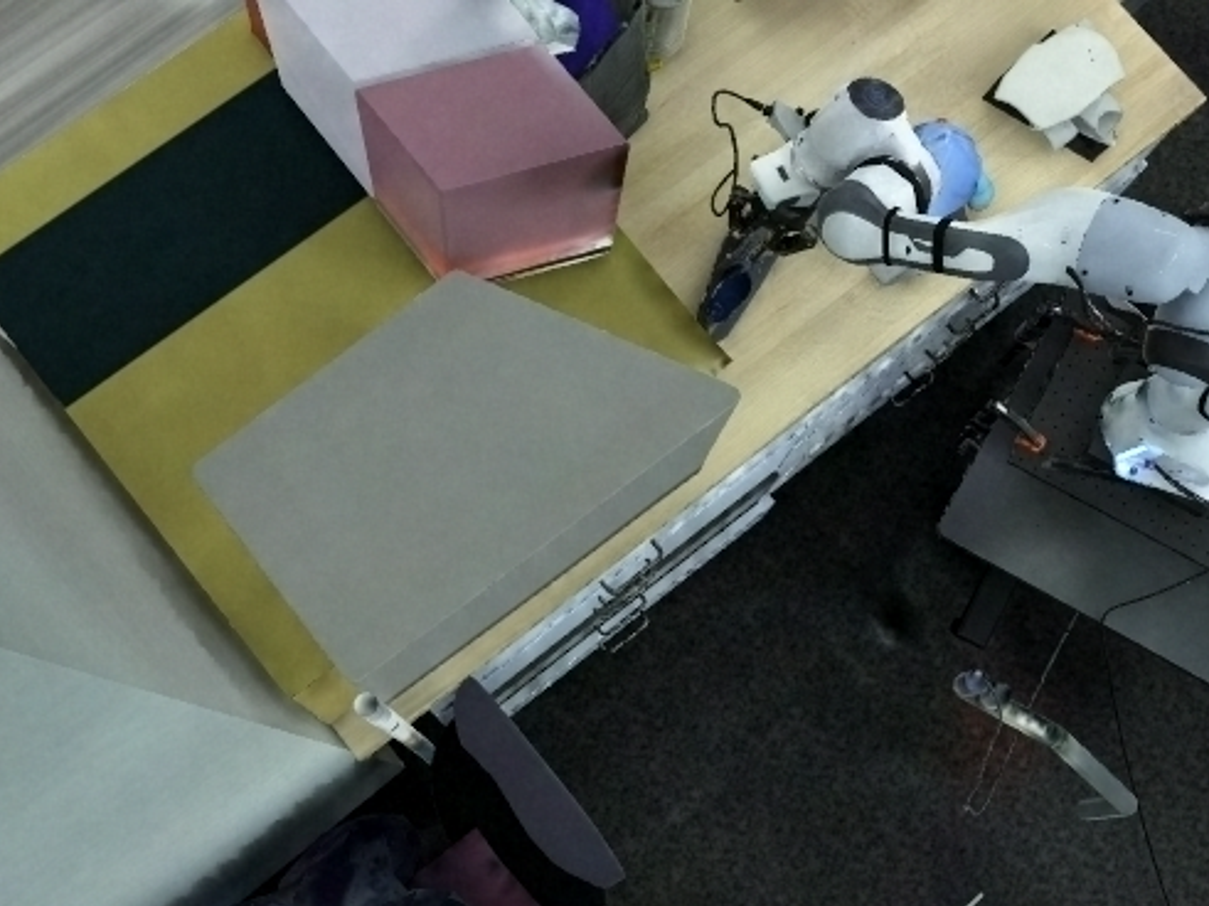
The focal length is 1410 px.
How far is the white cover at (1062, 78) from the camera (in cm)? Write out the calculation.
True size ≈ 18.4 cm
Opposite edges: (1030, 46), (1112, 129)
Apparent size = √((1112 − 1030)² + (129 − 46)²) = 117 px
Distance from the camera = focal length × true size ÷ apparent size = 1410 × 18.4 ÷ 117 = 221.7 cm
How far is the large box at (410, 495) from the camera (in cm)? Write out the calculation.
True size ≈ 43.7 cm
Opposite edges: (280, 593), (621, 337)
Apparent size = √((621 − 280)² + (593 − 337)²) = 426 px
Distance from the camera = focal length × true size ÷ apparent size = 1410 × 43.7 ÷ 426 = 144.6 cm
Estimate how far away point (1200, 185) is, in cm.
316.3
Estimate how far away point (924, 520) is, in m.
2.99
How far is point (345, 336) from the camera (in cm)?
175.8
